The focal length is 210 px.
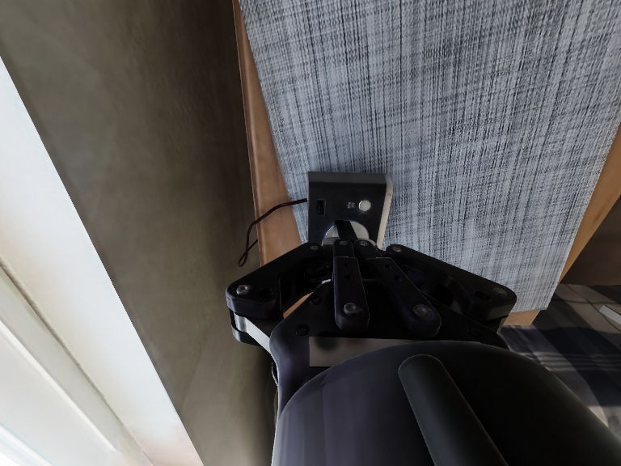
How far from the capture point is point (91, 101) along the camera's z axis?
0.451ft

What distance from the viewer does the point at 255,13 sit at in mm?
170

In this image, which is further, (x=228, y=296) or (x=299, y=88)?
(x=299, y=88)

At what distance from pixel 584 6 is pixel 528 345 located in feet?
2.12

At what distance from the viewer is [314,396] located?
1.72 inches

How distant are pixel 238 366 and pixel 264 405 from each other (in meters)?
0.46

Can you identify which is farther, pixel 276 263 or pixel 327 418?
pixel 276 263

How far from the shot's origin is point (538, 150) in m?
0.22

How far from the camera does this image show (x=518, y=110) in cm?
20.3

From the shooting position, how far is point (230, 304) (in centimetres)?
8.8

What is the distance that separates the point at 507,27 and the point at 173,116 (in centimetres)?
31.2

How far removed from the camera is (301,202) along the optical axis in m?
0.23

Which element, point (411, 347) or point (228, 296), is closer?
point (411, 347)

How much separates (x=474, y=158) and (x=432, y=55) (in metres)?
0.11

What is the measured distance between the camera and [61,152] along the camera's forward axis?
0.398 ft

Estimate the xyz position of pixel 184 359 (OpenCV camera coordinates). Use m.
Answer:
(-0.149, 0.150, 0.252)

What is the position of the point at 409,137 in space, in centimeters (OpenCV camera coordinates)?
(9.9, -9.5, 21.3)
